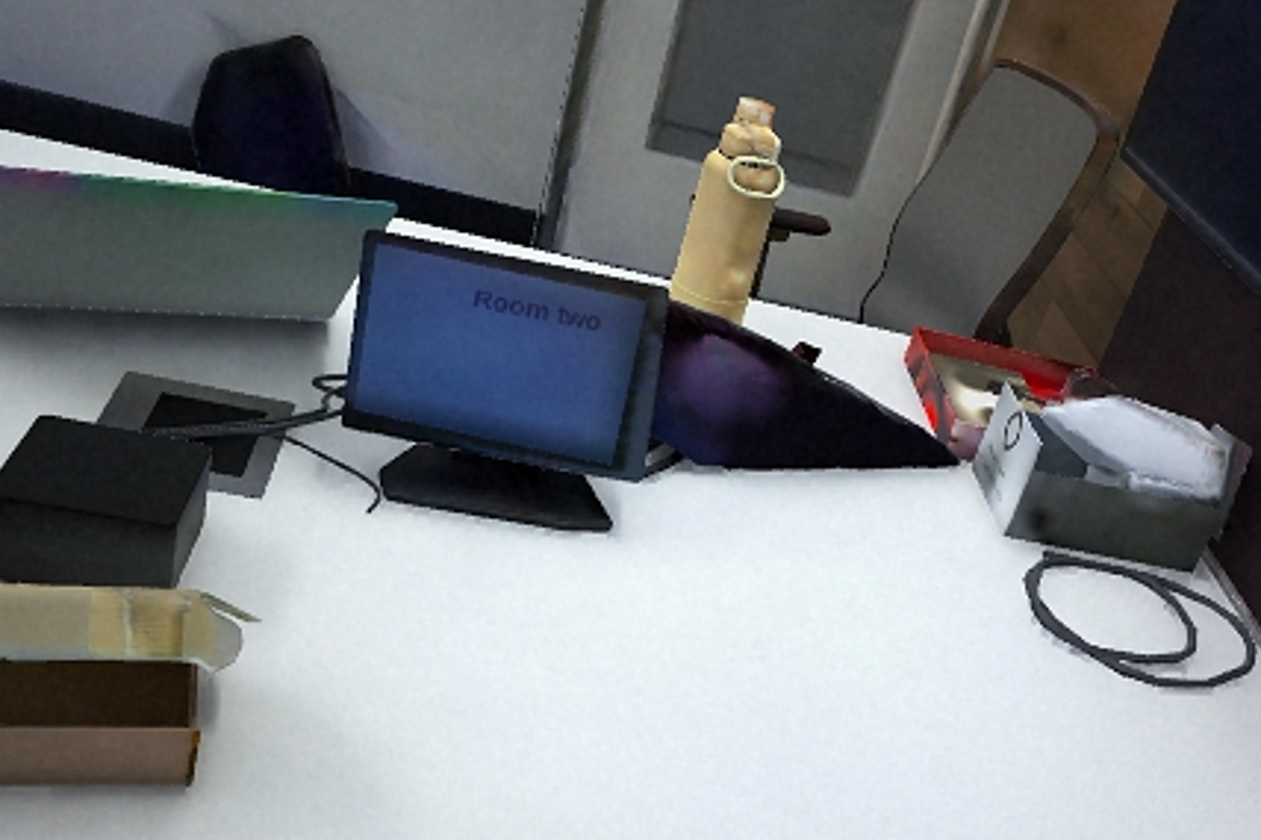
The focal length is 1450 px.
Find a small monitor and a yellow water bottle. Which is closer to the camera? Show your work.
Small monitor: at (431, 352), depth: about 118.1 cm
Yellow water bottle: at (735, 198), depth: about 158.9 cm
Depths: 118.1 < 158.9
Closer to the camera: small monitor
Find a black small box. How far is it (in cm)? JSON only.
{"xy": [137, 526], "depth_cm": 95.9}
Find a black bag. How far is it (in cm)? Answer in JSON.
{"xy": [717, 396], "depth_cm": 137.6}
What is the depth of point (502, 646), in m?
1.066
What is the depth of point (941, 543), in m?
1.403
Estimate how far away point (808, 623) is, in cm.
121.3
